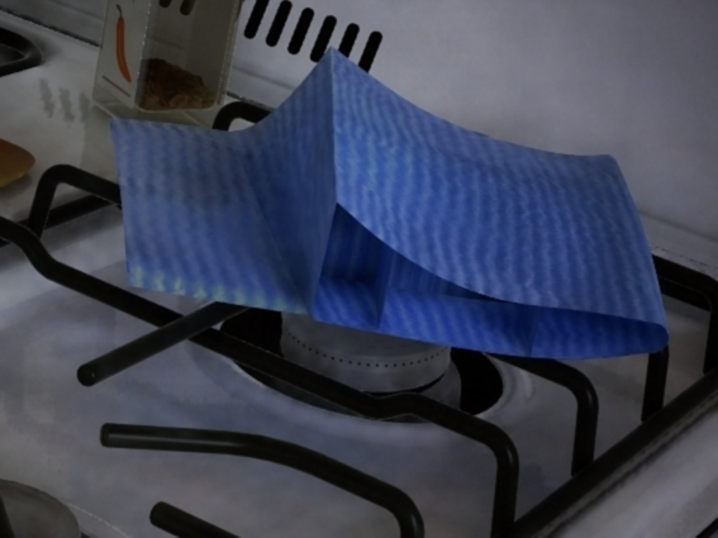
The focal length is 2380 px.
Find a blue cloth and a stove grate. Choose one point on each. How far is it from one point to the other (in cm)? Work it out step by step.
Blue cloth: at (366, 238), depth ~ 75.8 cm
Stove grate: at (0, 229), depth ~ 76.0 cm
Difference in the image plane ~ 11.7 cm
Depth difference = 76.0 - 75.8 = 0.2 cm
Straight-line distance = sqrt(difference in the image plane**2 + depth difference**2) = sqrt(11.7**2 + 0.2**2) = 11.7 cm
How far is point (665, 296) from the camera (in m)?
0.897
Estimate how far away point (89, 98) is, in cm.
96.9
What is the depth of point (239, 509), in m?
0.723
